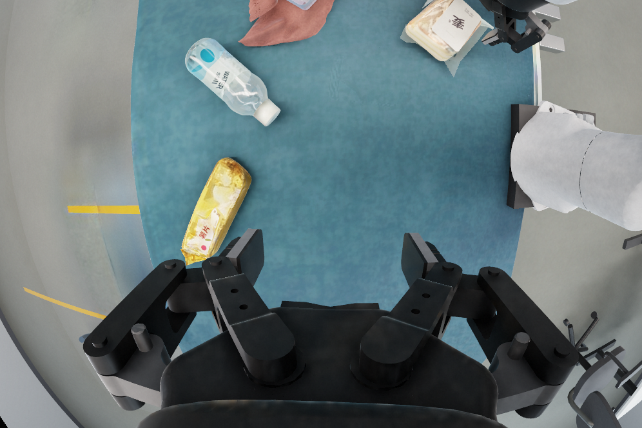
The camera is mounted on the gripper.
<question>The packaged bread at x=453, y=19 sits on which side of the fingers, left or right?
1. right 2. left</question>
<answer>1.</answer>
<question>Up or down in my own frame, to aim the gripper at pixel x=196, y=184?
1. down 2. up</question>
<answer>1.</answer>
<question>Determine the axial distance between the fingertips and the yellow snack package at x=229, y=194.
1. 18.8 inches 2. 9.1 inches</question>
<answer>2.</answer>
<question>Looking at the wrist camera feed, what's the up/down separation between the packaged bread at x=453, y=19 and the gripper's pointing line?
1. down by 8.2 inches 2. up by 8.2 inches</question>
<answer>2.</answer>
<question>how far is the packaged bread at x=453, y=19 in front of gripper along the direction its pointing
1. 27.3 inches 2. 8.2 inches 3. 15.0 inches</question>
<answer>2.</answer>
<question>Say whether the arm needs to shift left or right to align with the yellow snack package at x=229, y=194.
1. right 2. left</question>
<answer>2.</answer>
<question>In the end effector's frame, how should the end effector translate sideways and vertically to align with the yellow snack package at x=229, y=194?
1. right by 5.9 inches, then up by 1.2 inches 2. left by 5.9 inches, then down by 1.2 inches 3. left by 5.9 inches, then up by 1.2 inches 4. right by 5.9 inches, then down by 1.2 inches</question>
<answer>2.</answer>
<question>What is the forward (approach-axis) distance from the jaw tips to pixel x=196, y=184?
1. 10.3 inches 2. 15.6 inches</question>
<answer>1.</answer>
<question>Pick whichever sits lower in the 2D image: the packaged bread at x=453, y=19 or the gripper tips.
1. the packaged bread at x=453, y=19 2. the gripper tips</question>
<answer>2.</answer>
